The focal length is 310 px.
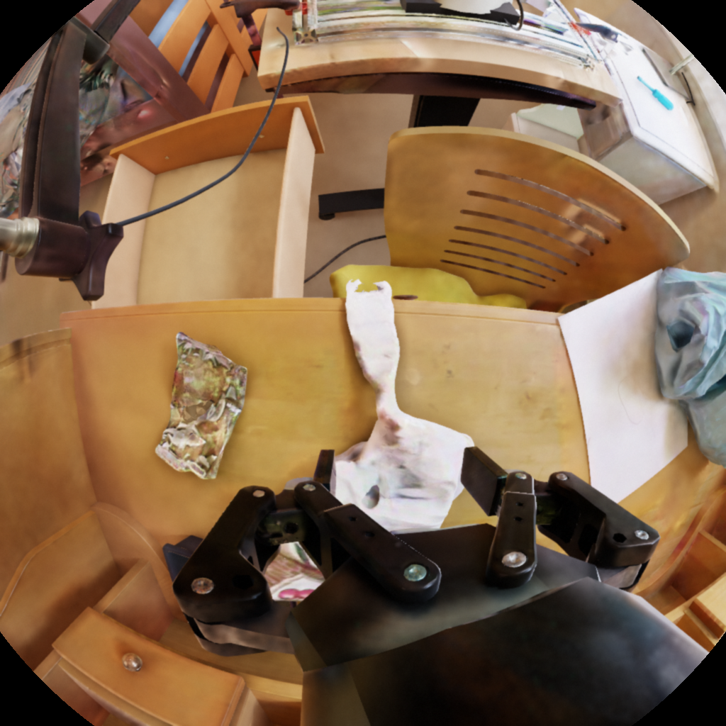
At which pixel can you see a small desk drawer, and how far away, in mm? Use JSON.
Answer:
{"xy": [228, 688], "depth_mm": 153}

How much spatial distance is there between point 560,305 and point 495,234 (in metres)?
0.271

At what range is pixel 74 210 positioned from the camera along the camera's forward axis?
0.073 meters

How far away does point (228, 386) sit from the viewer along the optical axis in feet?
0.945

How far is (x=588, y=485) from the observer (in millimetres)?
95

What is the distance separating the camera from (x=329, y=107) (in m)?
0.971

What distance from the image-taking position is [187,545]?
29.8 cm

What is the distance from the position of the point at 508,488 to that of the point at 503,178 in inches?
13.09

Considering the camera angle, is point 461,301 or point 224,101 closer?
point 461,301

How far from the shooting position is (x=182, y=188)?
0.434 meters

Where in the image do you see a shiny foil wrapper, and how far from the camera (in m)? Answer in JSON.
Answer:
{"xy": [219, 379], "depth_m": 0.283}

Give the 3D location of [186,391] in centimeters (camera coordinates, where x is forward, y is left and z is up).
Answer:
(28.9, 18.4, -2.9)

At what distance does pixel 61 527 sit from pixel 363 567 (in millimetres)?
502

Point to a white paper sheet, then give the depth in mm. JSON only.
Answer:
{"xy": [615, 356], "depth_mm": 278}

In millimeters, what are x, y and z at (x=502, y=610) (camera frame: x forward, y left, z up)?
(31, -19, -35)

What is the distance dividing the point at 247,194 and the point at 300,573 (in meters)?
0.523

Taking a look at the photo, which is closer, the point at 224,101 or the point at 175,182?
the point at 175,182

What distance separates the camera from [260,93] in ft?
3.179

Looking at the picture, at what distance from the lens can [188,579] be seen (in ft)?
0.175

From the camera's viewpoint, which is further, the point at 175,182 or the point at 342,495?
the point at 175,182
